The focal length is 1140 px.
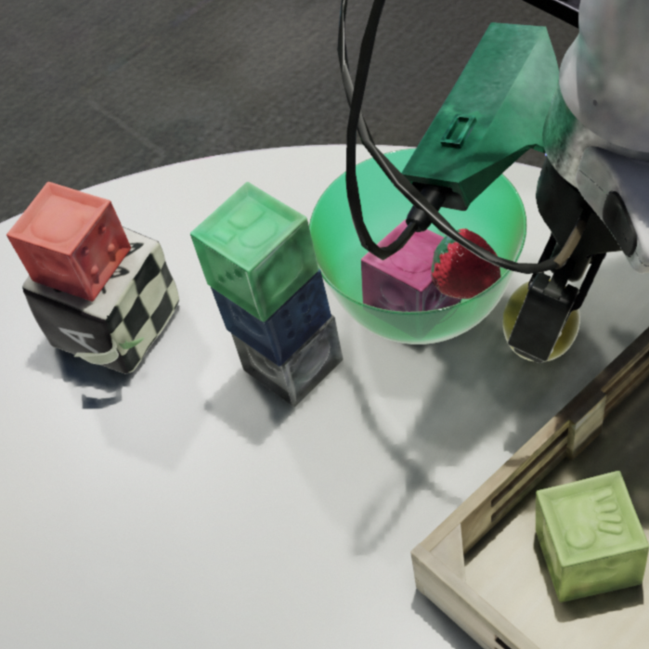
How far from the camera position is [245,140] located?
2.055 meters

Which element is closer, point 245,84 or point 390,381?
point 390,381

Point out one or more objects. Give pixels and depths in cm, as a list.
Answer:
- red-orange block [89,259]: 79.4 cm
- light green block [573,516]: 68.4 cm
- grey block [317,349]: 80.8 cm
- blue block [282,333]: 77.0 cm

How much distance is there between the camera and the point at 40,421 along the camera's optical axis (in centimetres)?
84.7

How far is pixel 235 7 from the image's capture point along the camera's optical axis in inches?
89.62

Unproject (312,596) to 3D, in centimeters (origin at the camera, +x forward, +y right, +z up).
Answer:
(73.6, -0.8, -17.7)

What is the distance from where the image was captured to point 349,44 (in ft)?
7.120

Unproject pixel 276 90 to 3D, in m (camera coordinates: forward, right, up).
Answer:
(2.122, -0.089, 0.429)

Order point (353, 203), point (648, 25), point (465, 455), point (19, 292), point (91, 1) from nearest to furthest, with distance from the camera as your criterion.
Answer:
point (648, 25), point (353, 203), point (465, 455), point (19, 292), point (91, 1)

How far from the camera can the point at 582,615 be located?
2.295 ft

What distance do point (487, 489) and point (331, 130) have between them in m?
1.412

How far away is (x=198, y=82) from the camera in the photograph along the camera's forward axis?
7.096 ft

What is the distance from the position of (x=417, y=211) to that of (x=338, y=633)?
27.9cm

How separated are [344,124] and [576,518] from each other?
144.7 centimetres

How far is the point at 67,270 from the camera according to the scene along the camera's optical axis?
31.15 inches

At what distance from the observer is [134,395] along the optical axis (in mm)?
850

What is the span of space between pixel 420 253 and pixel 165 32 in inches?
62.04

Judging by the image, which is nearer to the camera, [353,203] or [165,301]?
[353,203]
